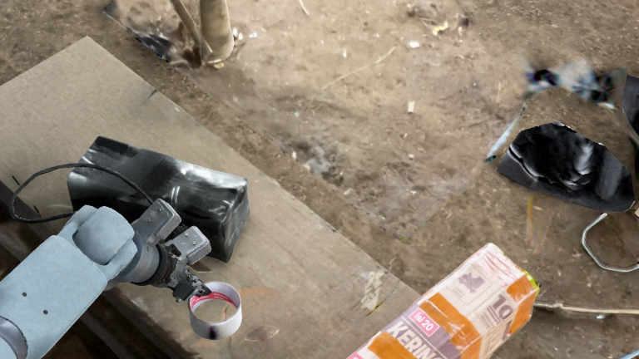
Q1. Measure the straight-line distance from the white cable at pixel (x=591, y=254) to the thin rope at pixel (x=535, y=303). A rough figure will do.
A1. ~0.2 m.

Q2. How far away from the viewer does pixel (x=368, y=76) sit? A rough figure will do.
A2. ~2.7 m.

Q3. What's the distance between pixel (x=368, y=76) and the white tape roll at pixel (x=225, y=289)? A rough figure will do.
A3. ~1.0 m.

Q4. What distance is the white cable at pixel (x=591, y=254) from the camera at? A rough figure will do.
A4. ~2.3 m.

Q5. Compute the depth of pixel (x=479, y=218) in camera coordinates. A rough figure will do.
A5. ~2.4 m.

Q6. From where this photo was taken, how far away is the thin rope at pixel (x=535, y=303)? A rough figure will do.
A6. ~2.2 m.

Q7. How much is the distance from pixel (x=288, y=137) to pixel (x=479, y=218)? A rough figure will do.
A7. ~0.5 m.

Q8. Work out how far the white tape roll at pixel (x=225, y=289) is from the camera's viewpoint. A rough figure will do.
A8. ~1.8 m.

